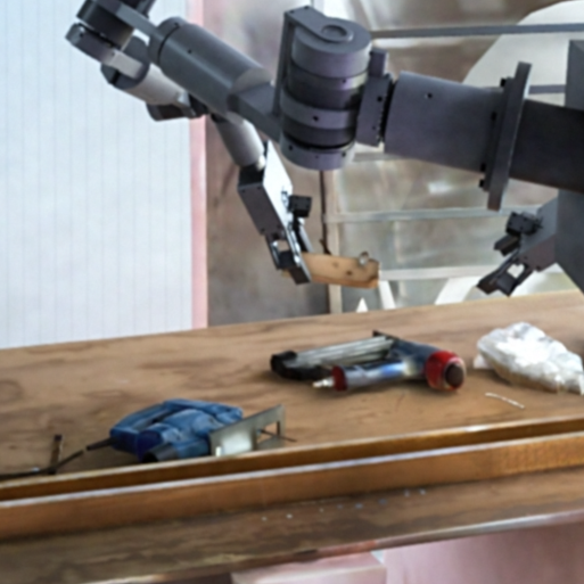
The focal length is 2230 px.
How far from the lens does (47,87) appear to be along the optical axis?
3972 millimetres

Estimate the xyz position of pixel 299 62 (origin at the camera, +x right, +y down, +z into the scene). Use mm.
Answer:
(9, -249, 2418)

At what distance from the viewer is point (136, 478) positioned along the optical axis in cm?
288.3

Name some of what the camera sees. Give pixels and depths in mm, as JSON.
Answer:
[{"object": "crumpled white bag", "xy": [544, 362], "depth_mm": 3363}, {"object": "long wooden strip", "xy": [501, 458], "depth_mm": 2999}, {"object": "tan wooden block", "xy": [344, 272], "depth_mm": 3210}]

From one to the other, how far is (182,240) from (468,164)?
1.632 metres

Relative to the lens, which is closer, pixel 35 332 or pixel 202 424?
pixel 202 424

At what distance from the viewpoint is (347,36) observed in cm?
241.9

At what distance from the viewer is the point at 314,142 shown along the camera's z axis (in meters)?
2.455

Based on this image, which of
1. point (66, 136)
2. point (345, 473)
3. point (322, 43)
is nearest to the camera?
point (322, 43)

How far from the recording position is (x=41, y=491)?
2839 millimetres

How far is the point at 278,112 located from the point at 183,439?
0.626 m

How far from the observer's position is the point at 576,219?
247.2cm

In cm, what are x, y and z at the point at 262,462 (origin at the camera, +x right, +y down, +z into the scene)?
(-3.9, 22.5, 294.4)

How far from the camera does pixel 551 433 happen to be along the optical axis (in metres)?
3.094

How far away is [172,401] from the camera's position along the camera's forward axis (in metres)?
3.119

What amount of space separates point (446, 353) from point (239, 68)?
0.891 metres

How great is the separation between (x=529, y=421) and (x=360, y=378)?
314mm

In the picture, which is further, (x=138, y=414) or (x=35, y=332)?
(x=35, y=332)
